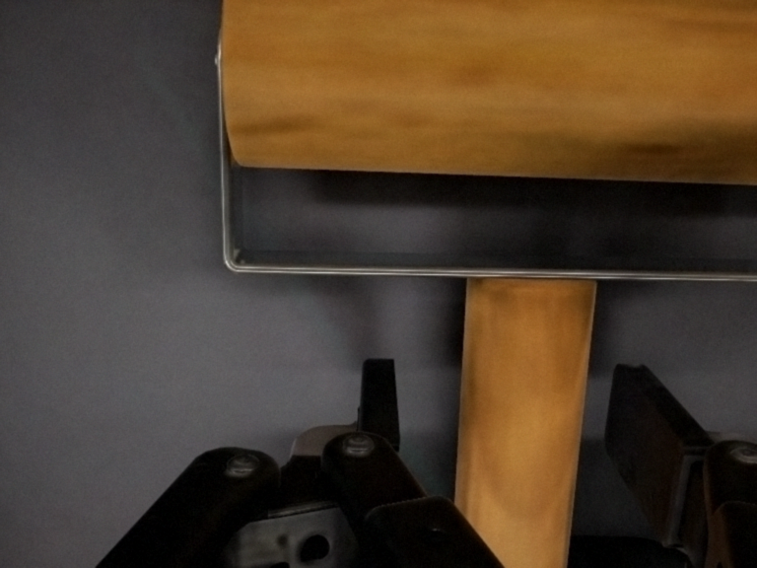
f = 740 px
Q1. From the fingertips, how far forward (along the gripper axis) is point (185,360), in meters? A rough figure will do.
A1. 0.01 meters

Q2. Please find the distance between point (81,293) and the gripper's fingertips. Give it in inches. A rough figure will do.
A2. 4 inches

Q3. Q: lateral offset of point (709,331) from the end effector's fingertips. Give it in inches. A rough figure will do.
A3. right: 2 inches

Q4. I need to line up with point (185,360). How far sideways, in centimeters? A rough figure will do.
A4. left: 7 centimeters

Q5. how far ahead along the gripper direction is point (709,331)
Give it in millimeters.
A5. 12 millimeters

